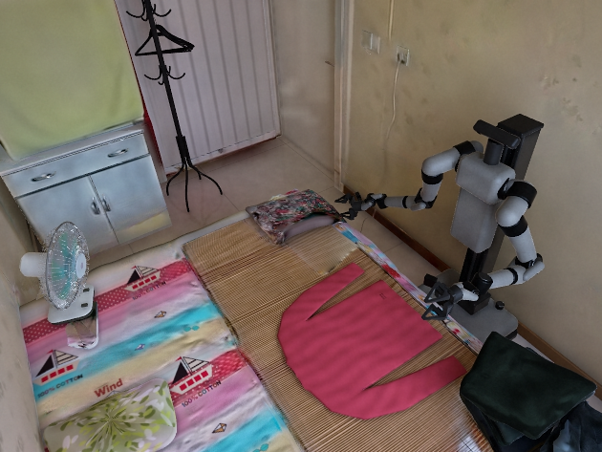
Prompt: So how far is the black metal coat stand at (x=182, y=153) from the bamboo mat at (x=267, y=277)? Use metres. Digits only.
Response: 1.5

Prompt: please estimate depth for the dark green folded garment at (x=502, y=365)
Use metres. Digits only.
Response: 1.5

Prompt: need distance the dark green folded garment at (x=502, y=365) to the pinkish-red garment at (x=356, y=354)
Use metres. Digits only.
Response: 0.5

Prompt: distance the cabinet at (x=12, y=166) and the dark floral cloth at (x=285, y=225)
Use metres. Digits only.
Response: 1.5

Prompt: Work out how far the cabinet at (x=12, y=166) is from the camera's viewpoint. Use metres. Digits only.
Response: 2.4

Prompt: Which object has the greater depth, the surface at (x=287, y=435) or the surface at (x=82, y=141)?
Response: surface at (x=82, y=141)

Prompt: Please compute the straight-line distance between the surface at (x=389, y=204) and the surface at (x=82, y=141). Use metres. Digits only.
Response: 1.8

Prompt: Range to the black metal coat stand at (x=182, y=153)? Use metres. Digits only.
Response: 3.2

